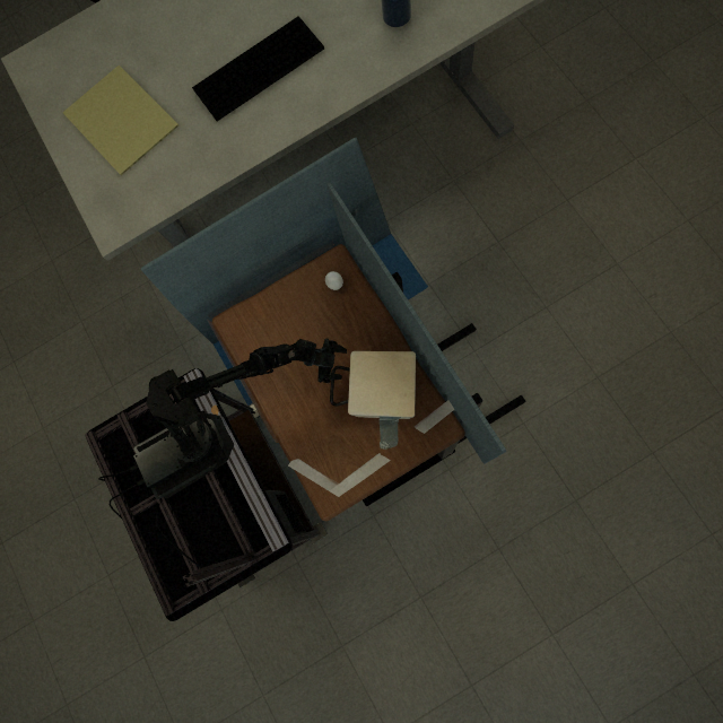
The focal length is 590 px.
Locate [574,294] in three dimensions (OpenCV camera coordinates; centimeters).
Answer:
(76.9, -24.3, 213.2)

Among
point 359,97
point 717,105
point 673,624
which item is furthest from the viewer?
point 717,105

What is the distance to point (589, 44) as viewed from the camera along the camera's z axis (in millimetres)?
2351

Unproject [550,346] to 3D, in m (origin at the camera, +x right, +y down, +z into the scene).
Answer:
(0.673, -0.054, 2.100)

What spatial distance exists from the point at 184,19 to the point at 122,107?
1.060 ft

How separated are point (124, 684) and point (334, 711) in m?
0.72

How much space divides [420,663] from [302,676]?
393mm

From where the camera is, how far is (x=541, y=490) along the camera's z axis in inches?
78.50

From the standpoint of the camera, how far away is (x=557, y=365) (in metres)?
2.08

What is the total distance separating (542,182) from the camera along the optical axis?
224.2cm

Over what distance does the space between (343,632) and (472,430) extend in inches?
40.03

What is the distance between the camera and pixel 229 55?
1656 mm

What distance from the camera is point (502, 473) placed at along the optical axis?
2.02 m

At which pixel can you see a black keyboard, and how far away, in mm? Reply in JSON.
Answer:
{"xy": [284, 42], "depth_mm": 1622}

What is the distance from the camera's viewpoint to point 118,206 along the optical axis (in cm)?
158.6

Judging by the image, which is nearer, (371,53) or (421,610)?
(371,53)

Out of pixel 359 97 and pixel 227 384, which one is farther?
pixel 227 384

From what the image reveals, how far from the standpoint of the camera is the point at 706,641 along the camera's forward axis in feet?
6.04
